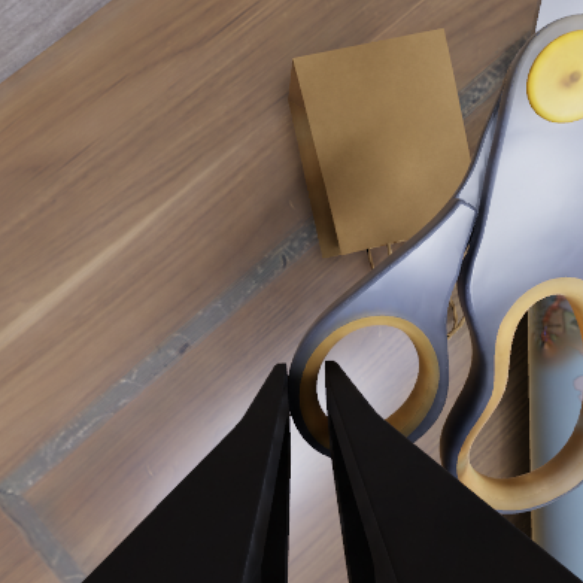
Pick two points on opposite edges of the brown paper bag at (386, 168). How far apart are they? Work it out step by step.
Actual span ≈ 14.6 cm
Edges: (362, 44), (401, 241)
Span in the image = √((401 − 362)² + (241 − 44)²) = 201 px
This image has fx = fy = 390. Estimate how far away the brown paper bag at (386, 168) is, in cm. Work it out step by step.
Depth = focal length × actual span ÷ span in the image = 390 × 14.6 ÷ 201 = 28.3 cm
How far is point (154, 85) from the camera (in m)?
0.338
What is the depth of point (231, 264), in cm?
33.3
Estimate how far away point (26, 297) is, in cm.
32.4
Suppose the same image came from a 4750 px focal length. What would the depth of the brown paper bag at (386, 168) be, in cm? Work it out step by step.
Depth = focal length × actual span ÷ span in the image = 4750 × 14.6 ÷ 201 = 345.0 cm
